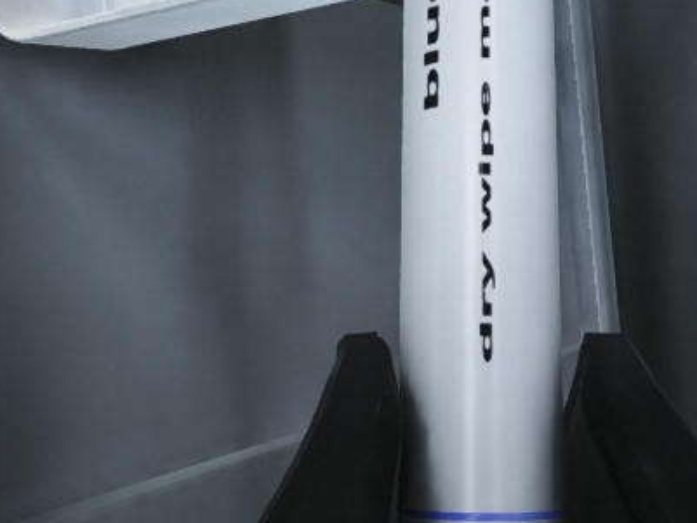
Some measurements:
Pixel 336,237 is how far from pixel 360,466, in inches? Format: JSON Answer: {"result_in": 8.6}
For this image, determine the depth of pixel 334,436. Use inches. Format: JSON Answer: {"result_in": 3.5}
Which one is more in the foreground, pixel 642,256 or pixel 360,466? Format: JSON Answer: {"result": "pixel 360,466"}
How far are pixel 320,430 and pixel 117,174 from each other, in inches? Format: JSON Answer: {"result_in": 6.2}
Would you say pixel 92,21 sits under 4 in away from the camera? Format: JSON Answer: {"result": false}
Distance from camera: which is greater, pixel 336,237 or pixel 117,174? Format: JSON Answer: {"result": "pixel 336,237"}
